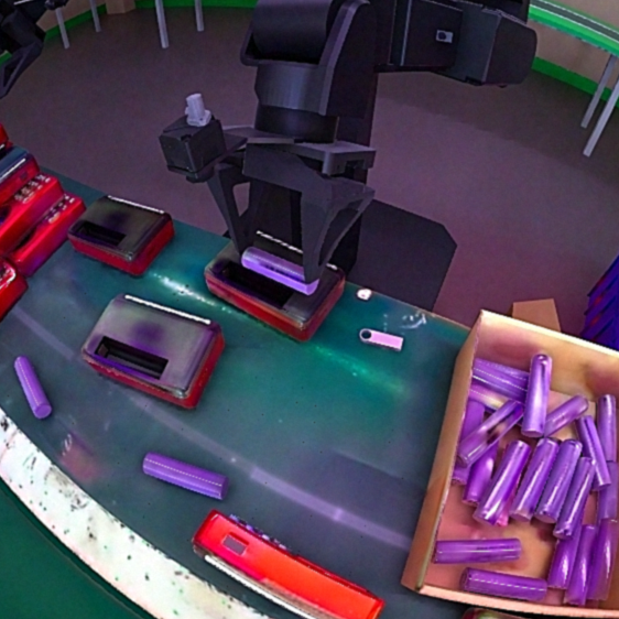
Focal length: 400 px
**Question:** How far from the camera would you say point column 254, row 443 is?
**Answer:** Roughly 299 mm.

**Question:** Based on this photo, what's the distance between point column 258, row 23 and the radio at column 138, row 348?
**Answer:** Roughly 255 mm.

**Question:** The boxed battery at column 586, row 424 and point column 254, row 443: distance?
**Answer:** Roughly 276 mm.

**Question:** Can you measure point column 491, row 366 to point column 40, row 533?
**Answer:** Roughly 411 mm.

